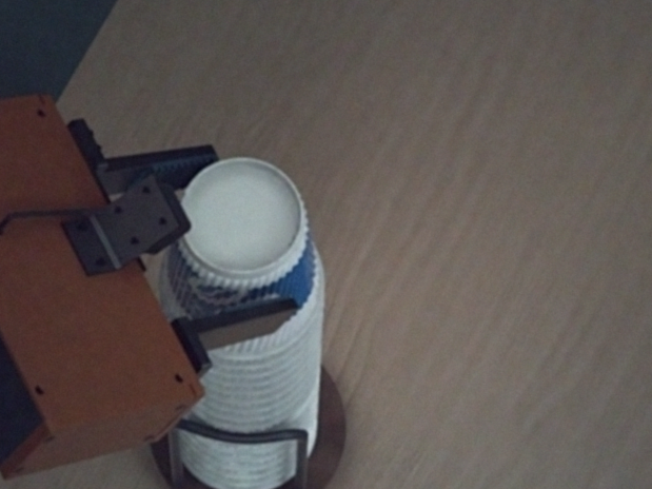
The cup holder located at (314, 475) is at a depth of 1.77 m.
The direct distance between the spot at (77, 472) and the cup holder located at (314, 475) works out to 0.13 m.
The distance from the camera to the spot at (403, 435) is 1.79 m.
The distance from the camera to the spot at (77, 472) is 1.78 m.
